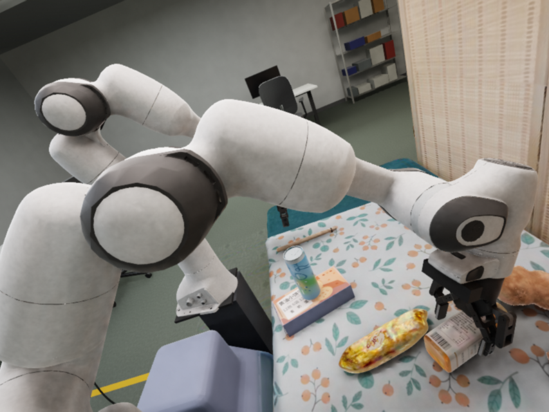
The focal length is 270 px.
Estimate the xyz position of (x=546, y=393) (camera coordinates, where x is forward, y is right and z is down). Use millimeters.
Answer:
(414, 444, 304)

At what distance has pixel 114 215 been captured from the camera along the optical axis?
0.22 meters

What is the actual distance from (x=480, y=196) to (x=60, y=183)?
20.06 inches

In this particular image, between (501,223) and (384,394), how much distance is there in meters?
0.38

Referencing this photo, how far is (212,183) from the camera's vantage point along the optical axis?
0.847ft

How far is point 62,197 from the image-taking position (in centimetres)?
28.0

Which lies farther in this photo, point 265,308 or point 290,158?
point 265,308

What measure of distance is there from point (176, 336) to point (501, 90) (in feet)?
7.11

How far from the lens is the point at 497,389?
0.44 m

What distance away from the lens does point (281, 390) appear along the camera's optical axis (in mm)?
591

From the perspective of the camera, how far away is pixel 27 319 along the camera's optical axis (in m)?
0.28

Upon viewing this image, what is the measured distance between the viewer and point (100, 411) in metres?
0.45

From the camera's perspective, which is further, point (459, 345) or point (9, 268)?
point (459, 345)

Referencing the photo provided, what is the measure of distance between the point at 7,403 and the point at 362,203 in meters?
1.02

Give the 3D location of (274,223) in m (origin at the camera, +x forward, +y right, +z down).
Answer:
(1.203, 0.005, 0.076)

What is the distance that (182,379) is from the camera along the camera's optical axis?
0.70m

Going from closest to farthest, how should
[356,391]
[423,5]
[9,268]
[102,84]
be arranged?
1. [9,268]
2. [356,391]
3. [102,84]
4. [423,5]
